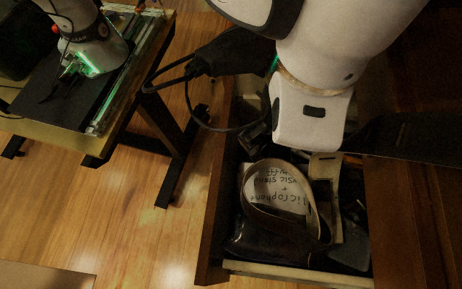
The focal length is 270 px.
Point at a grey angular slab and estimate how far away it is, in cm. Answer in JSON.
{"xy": [357, 259], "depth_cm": 36.6}
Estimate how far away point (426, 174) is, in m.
0.253
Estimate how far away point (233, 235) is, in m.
0.396
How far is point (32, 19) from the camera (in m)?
0.876
